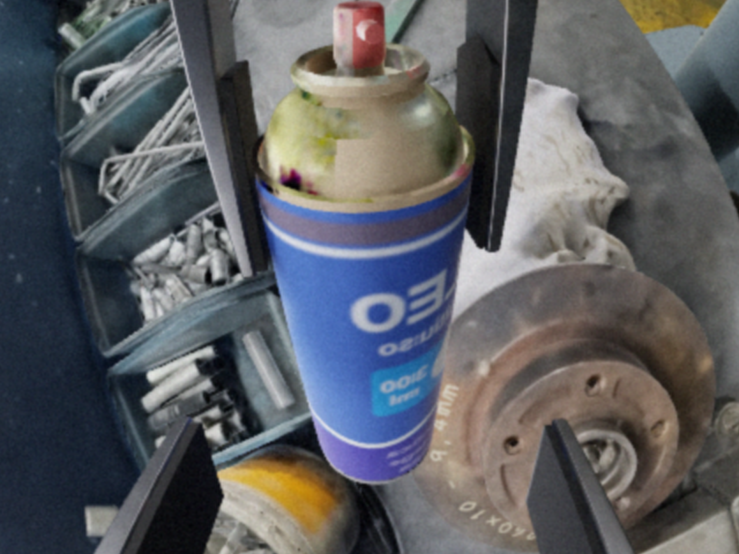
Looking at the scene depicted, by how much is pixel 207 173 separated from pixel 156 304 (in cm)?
16.8

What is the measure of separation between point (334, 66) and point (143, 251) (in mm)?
467

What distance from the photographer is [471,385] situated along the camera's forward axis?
0.319m

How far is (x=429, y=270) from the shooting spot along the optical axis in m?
0.117

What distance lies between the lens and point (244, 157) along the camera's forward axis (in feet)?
0.343

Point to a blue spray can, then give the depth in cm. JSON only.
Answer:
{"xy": [367, 249], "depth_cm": 10.5}

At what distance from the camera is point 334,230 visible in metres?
0.102

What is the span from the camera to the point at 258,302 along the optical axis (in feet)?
1.402

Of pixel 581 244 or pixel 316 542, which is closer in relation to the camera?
pixel 316 542

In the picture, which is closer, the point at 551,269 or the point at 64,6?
the point at 551,269

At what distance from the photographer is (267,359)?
17.53 inches

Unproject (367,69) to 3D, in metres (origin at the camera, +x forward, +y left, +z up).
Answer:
(0.099, 0.001, 0.046)

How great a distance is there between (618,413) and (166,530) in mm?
282

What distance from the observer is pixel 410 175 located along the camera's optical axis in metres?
0.099

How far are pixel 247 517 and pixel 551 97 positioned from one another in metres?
0.419

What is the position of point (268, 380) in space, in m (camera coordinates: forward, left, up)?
(0.439, 0.098, -0.097)

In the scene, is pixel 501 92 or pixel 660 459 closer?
pixel 501 92

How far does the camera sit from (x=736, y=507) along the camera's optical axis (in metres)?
0.251
